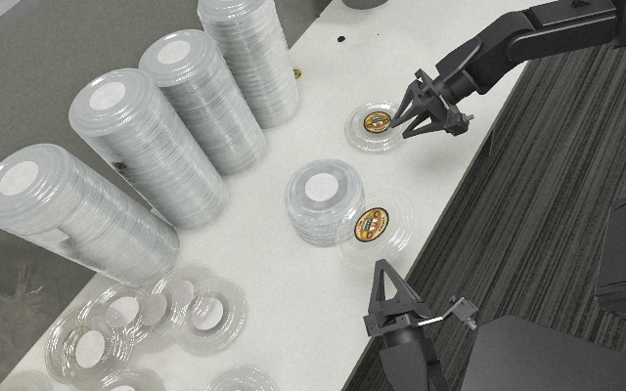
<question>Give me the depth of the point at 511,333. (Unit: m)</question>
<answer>1.24</answer>
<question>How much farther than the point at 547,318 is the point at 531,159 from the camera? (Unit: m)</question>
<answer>0.33</answer>
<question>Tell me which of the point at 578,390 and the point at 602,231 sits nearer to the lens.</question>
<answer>point at 578,390</answer>
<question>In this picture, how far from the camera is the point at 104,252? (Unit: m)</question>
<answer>0.82</answer>
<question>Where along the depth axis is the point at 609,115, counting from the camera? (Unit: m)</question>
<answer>1.82</answer>
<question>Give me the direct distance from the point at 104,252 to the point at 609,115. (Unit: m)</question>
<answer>1.89</answer>
